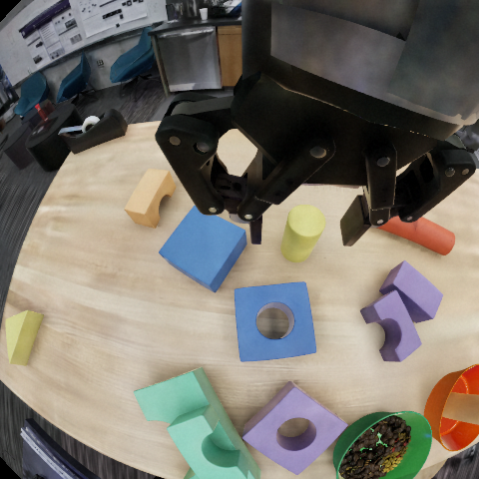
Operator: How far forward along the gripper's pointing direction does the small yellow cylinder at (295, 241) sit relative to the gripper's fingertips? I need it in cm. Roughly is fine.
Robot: About 6 cm, forward only.
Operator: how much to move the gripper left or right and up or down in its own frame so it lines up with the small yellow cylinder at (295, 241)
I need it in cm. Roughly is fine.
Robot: Move 1 cm right and 2 cm up.
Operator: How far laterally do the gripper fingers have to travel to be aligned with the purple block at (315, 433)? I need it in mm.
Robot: It's 24 mm right.
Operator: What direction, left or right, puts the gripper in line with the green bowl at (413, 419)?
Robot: For the green bowl at (413, 419), it's right.
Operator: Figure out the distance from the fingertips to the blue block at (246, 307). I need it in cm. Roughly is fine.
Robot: 10 cm from the fingertips.
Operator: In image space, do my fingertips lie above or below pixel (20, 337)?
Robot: In the frame, the fingertips are above pixel (20, 337).
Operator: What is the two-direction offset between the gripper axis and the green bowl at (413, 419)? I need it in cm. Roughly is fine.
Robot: You'd move 14 cm right and 19 cm down.
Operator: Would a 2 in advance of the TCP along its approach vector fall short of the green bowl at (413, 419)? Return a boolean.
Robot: true
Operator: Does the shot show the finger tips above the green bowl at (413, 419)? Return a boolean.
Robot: True.
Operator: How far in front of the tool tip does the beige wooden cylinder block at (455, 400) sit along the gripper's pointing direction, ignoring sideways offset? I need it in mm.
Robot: I'd say 80 mm.
